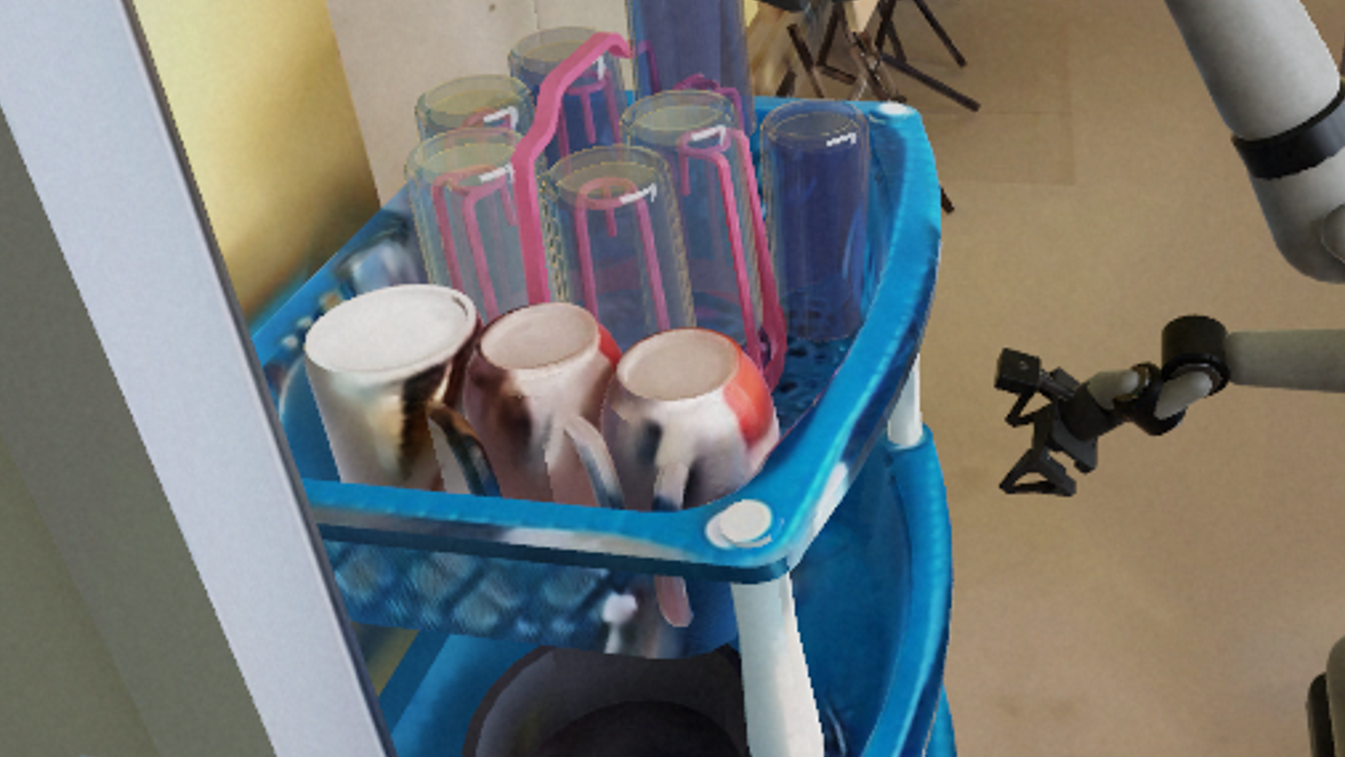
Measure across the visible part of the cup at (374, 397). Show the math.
Actual size ≈ 6.8 cm
Edges: (316, 404), (461, 389)
Size in the image = √((461 - 316)² + (404 - 389)²) = 146 px
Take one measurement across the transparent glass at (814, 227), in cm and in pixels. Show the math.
Actual size ≈ 14.7 cm
Edges: (814, 98), (814, 339)
Size in the image = 339 - 98 = 241 px
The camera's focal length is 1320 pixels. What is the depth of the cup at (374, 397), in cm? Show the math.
Depth = focal length × actual size / size in the image = 1320 × 6.8 / 146 = 61.5 cm
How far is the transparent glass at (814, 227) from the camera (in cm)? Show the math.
Depth = focal length × actual size / size in the image = 1320 × 14.7 / 241 = 80.5 cm
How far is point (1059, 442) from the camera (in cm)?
132.9
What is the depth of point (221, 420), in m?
0.421
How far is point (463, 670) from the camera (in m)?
0.827
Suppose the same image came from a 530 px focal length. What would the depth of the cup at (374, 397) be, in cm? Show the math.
Depth = focal length × actual size / size in the image = 530 × 6.8 / 146 = 24.7 cm
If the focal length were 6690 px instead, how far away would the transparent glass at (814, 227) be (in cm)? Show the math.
Depth = focal length × actual size / size in the image = 6690 × 14.7 / 241 = 408.1 cm
